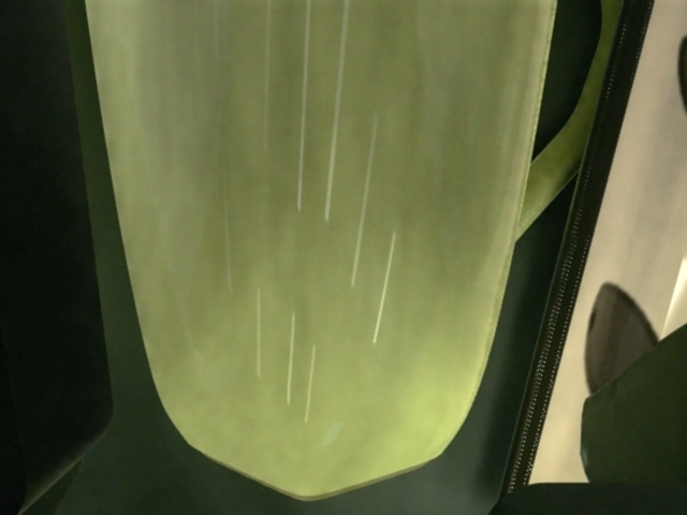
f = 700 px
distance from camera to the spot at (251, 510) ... 19.1 centimetres
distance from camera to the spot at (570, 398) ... 15.9 centimetres
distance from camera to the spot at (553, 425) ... 15.6 centimetres
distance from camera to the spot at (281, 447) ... 11.3 centimetres
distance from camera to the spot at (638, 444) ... 9.1 centimetres
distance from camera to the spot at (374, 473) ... 12.5 centimetres
